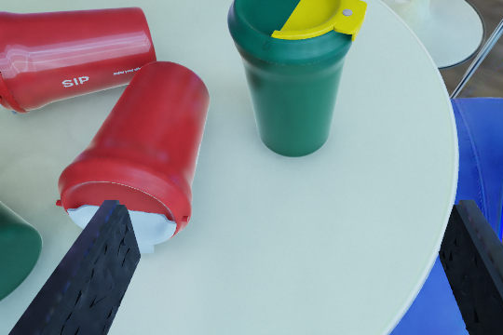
how far left-right is the green tumbler at (298, 109) relative to the hand
Tell me briefly. -> Best guess: 0.3 centimetres to the right.
What depth does the camera see the green tumbler at (298, 109) at? Tell me briefly. -> 29.5 centimetres from the camera.
which one closer to gripper, the spot at (119, 112) or the spot at (132, 204)? Answer in a sentence. -> Closer one's the spot at (132, 204).
How distant is the red tumbler at (165, 96) from the gripper fingertips? Answer in a sentence. -> The red tumbler at (165, 96) is 21.7 centimetres away.
